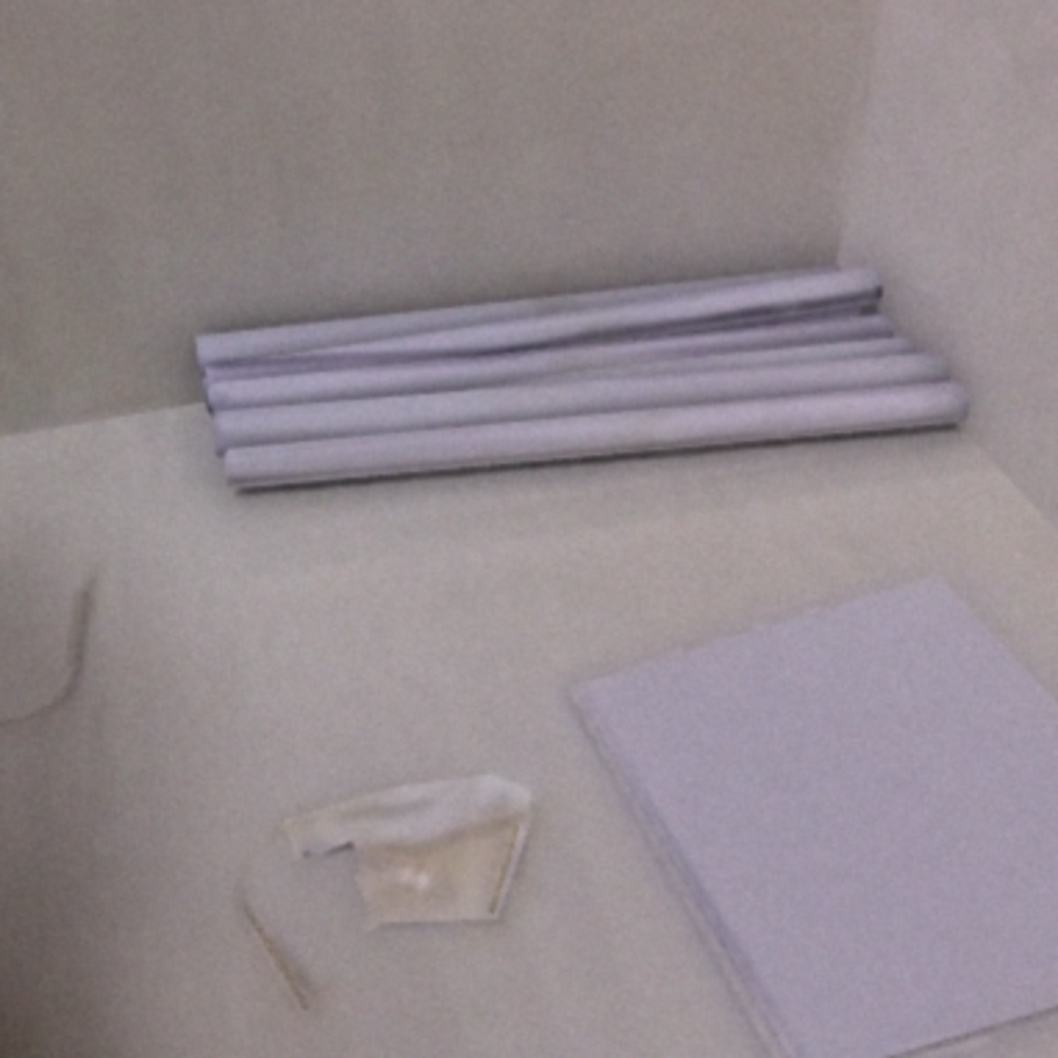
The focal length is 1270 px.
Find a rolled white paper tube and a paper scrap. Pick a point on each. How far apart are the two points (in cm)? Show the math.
Rolled white paper tube: pixel (445, 440), depth ≈ 36.0 cm
Paper scrap: pixel (445, 801), depth ≈ 27.7 cm
Difference in the image plane ≈ 7.9 cm
Depth difference = 36.0 - 27.7 = 8.3 cm
Straight-line distance = √(difference in the image plane² + depth difference²) = √(7.9² + 8.3²) = 11.5 cm
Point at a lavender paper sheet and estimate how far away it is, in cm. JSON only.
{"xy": [992, 820], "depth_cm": 26.1}
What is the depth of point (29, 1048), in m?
0.244
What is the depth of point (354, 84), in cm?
35.1
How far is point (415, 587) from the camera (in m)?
0.332
